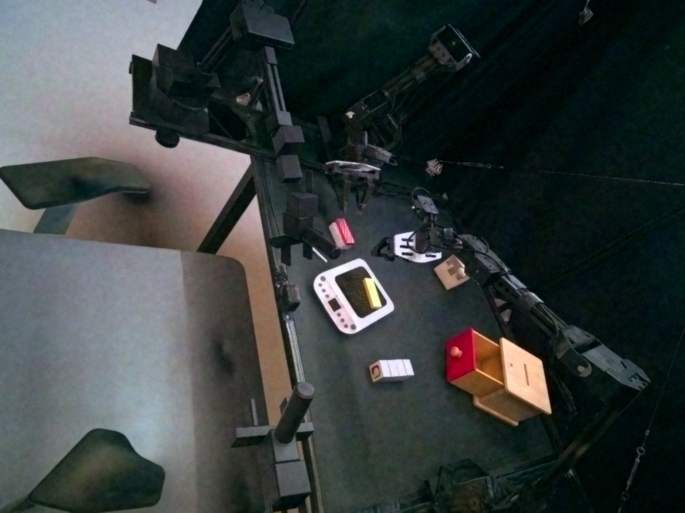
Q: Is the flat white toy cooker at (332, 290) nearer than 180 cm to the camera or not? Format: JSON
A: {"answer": true}
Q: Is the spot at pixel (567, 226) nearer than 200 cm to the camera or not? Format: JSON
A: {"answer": true}
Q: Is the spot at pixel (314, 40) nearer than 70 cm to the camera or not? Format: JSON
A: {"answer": false}
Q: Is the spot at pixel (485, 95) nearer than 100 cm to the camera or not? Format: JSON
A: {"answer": false}
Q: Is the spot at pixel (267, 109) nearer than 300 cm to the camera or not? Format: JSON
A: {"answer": true}
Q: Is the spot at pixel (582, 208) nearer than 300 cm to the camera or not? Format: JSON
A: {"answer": true}
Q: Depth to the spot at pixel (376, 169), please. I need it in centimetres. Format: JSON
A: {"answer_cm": 107.3}
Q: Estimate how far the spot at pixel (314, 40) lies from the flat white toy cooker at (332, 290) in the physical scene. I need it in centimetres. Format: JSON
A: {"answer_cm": 62.4}
